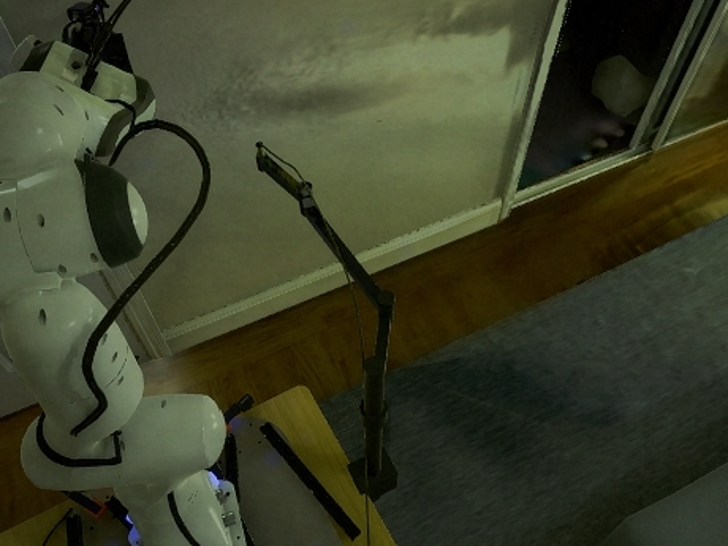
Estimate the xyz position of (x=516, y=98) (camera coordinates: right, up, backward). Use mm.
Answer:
(478, 544, -2109)

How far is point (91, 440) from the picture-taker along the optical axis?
78.4 cm

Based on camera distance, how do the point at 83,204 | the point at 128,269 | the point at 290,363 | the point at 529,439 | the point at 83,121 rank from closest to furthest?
the point at 83,204 → the point at 83,121 → the point at 128,269 → the point at 529,439 → the point at 290,363

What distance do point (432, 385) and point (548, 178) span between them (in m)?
1.062

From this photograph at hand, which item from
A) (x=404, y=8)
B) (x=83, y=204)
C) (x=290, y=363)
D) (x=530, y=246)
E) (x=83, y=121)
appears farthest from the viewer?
(x=530, y=246)

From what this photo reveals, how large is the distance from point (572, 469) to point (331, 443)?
107.2cm

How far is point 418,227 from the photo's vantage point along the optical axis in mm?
2411

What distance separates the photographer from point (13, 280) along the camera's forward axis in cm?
67.8

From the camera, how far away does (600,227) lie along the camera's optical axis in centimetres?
260.0

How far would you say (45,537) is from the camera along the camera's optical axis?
1.195m

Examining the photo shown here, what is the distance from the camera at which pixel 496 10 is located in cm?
178.4

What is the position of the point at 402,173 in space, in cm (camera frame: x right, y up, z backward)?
(12.3, 31.4, -213.3)

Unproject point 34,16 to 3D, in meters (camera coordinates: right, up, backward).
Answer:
(-0.610, 0.475, -1.272)

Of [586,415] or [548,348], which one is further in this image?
[548,348]

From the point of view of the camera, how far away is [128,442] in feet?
2.791

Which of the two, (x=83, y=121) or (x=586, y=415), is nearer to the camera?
(x=83, y=121)

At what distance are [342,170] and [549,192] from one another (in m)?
1.075

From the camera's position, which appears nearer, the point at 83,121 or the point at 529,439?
the point at 83,121

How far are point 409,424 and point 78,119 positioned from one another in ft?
5.214

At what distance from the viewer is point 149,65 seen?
1.454m

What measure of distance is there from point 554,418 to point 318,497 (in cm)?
117.0

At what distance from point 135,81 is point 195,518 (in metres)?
0.674

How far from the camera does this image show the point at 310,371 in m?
2.259
